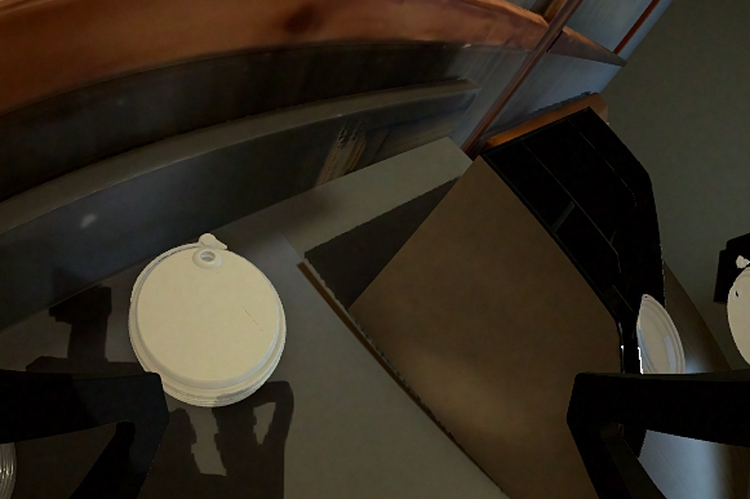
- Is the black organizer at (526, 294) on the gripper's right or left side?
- Looks like right.
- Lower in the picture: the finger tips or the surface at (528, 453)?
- In the picture, the surface at (528, 453) appears lower than the finger tips.
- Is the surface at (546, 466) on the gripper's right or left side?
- Looks like right.
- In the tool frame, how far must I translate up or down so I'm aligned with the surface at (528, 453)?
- Go 10.3 centimeters down.
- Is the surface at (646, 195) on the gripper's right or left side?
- Looks like right.
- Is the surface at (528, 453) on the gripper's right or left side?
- Looks like right.
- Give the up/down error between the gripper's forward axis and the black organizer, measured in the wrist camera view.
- Nudge it 0.7 centimeters up.
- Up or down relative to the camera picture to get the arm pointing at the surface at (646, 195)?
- Go up.
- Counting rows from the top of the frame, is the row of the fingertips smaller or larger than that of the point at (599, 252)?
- The row number is larger for the fingertips.
